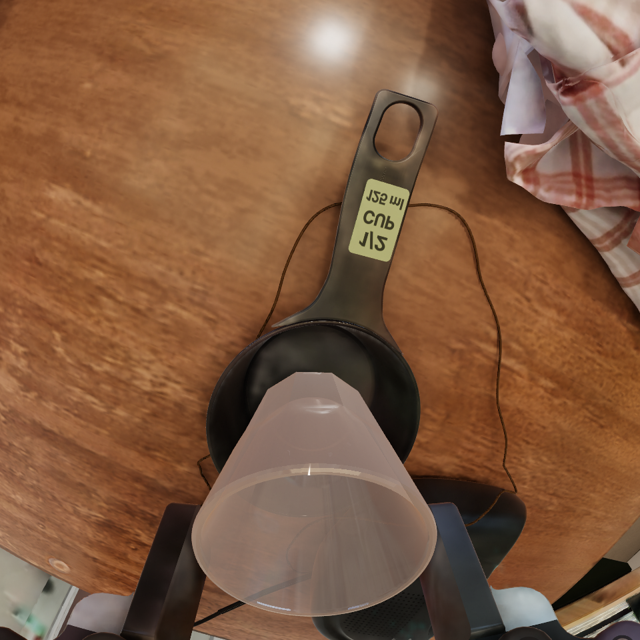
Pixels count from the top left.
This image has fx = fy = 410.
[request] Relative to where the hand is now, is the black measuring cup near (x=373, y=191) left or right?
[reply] right
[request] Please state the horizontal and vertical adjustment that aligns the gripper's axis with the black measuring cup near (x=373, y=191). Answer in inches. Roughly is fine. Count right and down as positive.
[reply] 1, -3
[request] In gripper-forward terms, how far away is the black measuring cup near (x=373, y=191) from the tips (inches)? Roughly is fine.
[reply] 2
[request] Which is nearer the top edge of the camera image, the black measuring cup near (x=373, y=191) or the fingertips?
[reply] the black measuring cup near (x=373, y=191)
